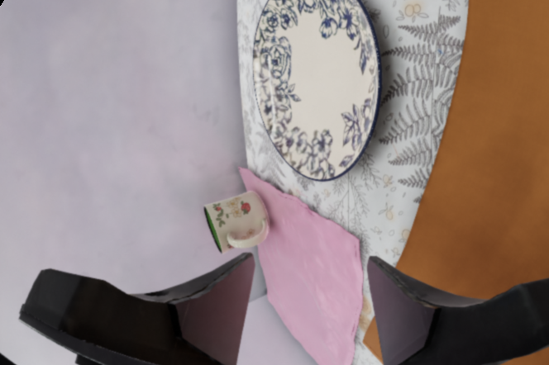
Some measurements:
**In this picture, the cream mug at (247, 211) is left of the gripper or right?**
left

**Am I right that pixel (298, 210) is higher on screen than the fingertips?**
yes

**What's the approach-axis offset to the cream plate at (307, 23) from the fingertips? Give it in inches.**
8

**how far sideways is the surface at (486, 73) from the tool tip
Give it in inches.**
right: 4

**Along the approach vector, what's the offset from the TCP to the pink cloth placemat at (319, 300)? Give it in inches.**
4

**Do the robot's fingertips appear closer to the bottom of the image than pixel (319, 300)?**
no

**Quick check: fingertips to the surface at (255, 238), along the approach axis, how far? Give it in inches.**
7

